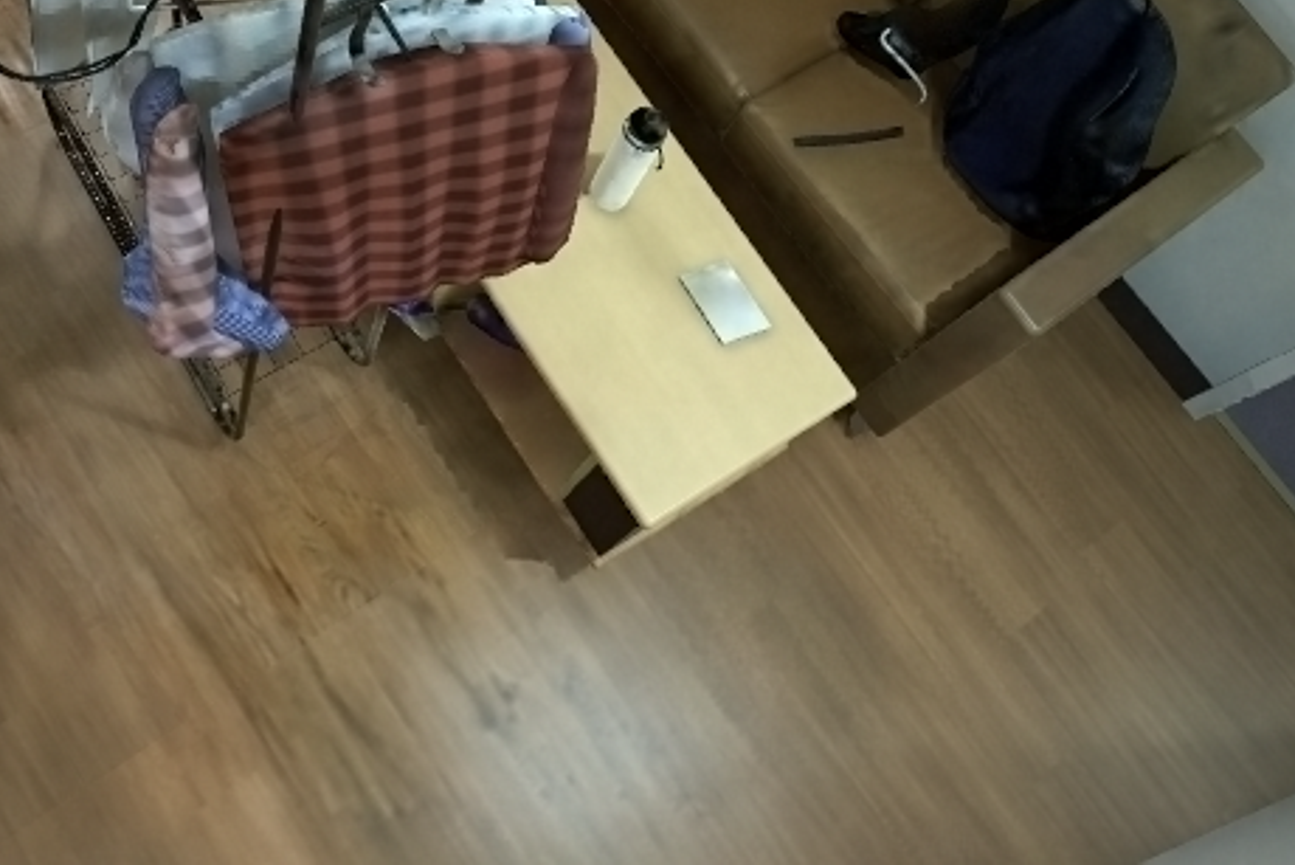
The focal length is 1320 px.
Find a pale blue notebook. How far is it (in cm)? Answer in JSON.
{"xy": [716, 305], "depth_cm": 240.6}
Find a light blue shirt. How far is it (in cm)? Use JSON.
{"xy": [536, 18], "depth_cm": 148.2}
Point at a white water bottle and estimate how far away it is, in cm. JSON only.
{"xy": [626, 164], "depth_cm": 229.1}
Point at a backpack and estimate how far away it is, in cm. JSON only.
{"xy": [1104, 88], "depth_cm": 239.7}
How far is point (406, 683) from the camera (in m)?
2.502
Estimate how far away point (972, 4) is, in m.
2.520
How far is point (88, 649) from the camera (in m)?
2.402
